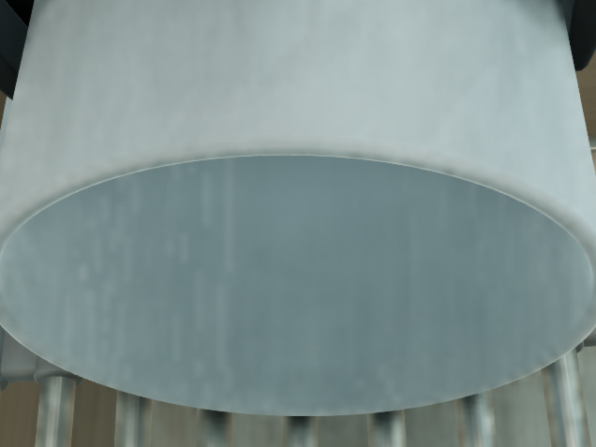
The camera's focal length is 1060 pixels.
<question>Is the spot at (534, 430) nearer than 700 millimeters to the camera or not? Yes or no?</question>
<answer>yes</answer>
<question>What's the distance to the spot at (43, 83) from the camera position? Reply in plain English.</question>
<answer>From the viewpoint of this photo, the spot at (43, 83) is 126 millimeters away.</answer>
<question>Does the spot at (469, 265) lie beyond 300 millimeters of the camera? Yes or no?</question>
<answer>no</answer>
